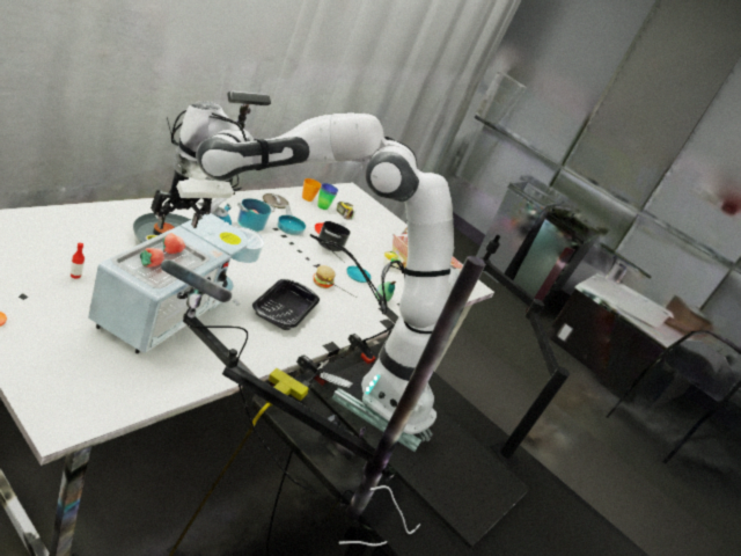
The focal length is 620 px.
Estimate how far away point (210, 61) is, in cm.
240.2
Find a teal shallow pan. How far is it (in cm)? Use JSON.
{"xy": [285, 225], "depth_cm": 241.5}
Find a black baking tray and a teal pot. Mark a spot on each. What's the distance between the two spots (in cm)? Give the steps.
Black baking tray: at (281, 294), depth ≈ 202.4 cm
Teal pot: at (247, 221), depth ≈ 226.4 cm
Offset in the image plane ≈ 30.7 cm
Depth offset = 226.4 - 202.4 = 24.0 cm
Distance = sqrt(offset in the image plane^2 + depth offset^2) = sqrt(30.7^2 + 24.0^2) = 39.0 cm
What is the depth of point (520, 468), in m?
1.727
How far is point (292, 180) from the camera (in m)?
3.189
